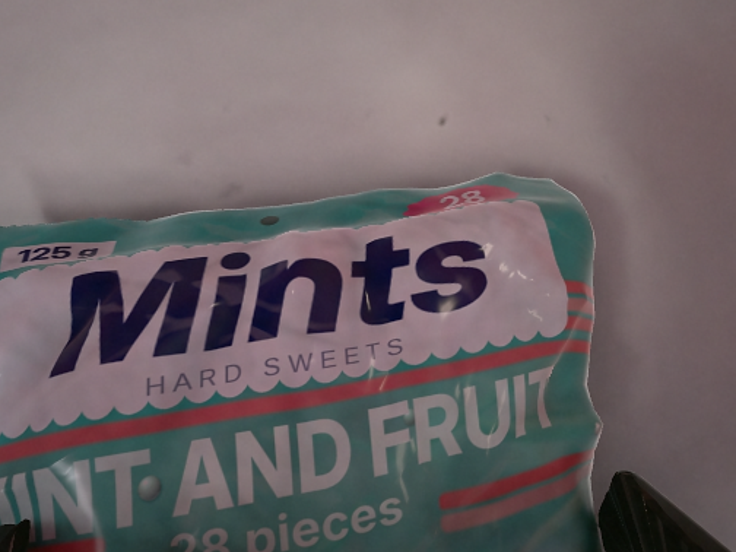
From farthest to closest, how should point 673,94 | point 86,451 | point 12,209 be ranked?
point 673,94 > point 12,209 > point 86,451

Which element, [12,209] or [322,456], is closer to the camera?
[322,456]

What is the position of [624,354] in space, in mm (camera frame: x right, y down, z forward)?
(65, 20, 134)

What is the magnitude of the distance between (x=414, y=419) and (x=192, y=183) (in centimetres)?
8.1

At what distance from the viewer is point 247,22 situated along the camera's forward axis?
0.442 feet

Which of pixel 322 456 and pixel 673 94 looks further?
pixel 673 94

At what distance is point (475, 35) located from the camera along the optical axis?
142 millimetres

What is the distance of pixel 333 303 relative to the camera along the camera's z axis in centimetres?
8.8

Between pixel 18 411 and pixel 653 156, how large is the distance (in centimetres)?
15.7

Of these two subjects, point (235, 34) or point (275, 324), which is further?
point (235, 34)

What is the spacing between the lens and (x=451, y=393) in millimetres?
86

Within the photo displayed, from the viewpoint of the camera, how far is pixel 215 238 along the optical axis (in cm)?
10.2

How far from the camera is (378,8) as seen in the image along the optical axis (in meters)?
0.140

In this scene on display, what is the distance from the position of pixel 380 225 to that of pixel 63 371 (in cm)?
6.0

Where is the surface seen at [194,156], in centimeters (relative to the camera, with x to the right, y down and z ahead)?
(-4.3, -3.0, 12.8)

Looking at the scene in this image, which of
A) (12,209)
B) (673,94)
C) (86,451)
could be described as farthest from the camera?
(673,94)

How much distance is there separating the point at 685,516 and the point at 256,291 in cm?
7.5

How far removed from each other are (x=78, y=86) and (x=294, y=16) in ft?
0.191

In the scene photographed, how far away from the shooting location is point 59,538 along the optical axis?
0.250 ft

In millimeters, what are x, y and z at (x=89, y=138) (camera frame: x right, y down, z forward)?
(-69, -34, 125)

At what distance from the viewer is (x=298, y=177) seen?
13.0 cm

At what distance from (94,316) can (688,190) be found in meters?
0.148

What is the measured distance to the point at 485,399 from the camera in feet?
0.285
